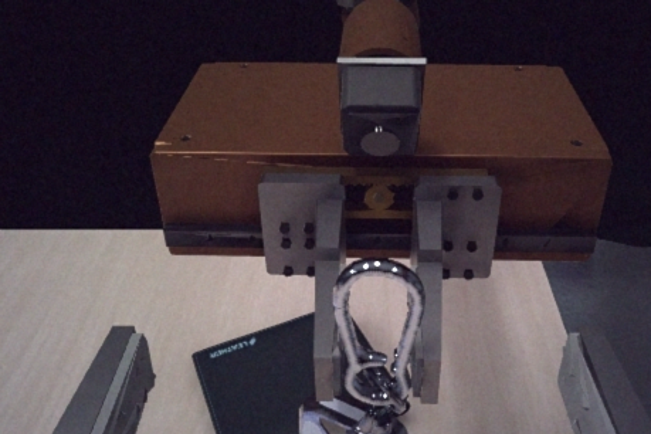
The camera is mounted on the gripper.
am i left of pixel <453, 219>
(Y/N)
Y
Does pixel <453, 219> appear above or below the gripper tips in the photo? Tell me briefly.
In the photo, pixel <453, 219> is above the gripper tips.
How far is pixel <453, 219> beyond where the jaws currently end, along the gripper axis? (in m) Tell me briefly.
About 0.085 m along the axis.
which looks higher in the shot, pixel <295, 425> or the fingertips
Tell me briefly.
In the shot, the fingertips appear higher than pixel <295, 425>.
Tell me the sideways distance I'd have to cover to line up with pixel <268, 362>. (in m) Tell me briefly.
0.059 m to the left, more or less.
